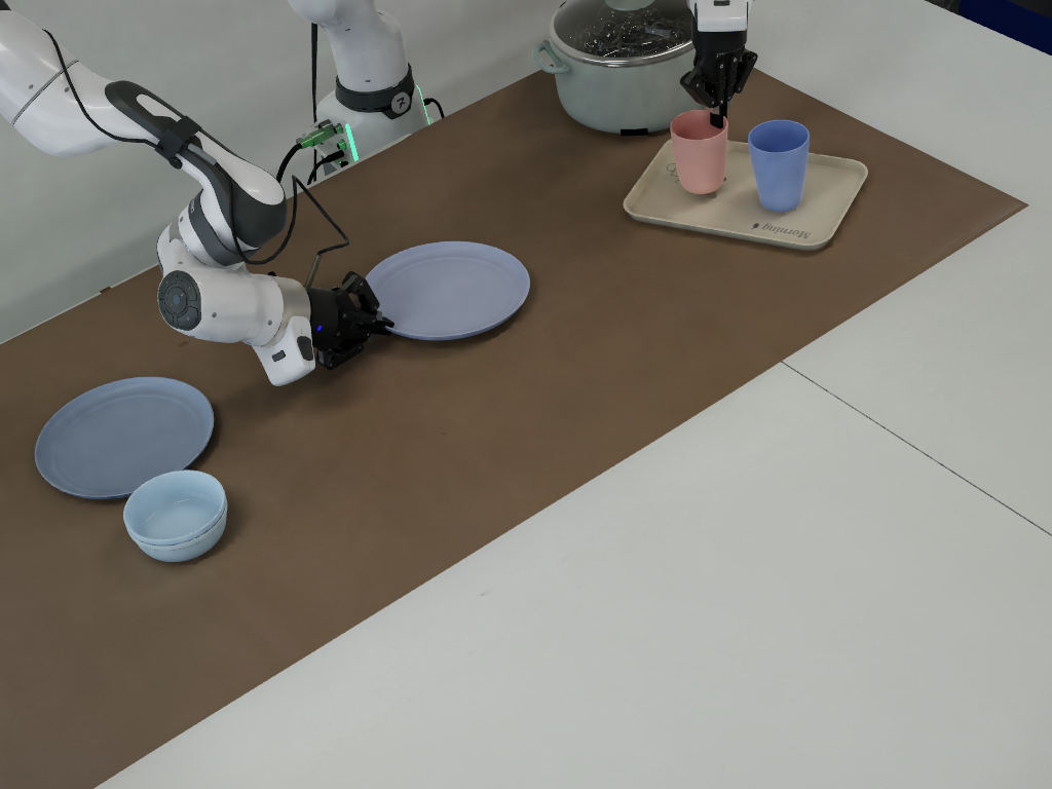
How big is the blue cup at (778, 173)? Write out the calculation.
True span ≈ 12.4 cm
Edges: (778, 120), (778, 211)
Span in the image = 211 - 120 = 91 px
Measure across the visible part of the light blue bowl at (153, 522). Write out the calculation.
True span ≈ 12.1 cm
Edges: (125, 524), (224, 491)
Span in the image = √((224 - 125)² + (524 - 491)²) = 104 px
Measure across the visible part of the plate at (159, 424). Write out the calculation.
True span ≈ 22.6 cm
Edges: (42, 475), (206, 397)
Span in the image = √((206 - 42)² + (475 - 397)²) = 182 px
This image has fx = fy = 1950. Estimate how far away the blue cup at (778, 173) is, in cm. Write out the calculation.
Distance from the camera = focal length × true span / span in the image = 1950 × 12.4 / 91 = 265.7 cm
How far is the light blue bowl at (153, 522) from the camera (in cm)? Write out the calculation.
Distance from the camera = focal length × true span / span in the image = 1950 × 12.1 / 104 = 226.9 cm
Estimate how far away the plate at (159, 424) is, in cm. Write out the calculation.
Distance from the camera = focal length × true span / span in the image = 1950 × 22.6 / 182 = 242.1 cm
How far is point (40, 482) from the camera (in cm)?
243.2
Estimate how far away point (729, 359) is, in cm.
245.9
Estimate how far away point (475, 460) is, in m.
2.368
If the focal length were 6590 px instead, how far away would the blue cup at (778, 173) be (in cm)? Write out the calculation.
Distance from the camera = focal length × true span / span in the image = 6590 × 12.4 / 91 = 898.0 cm
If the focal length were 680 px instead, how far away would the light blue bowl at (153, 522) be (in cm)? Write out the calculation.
Distance from the camera = focal length × true span / span in the image = 680 × 12.1 / 104 = 79.1 cm
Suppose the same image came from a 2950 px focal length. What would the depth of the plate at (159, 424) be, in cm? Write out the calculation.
Distance from the camera = focal length × true span / span in the image = 2950 × 22.6 / 182 = 366.3 cm
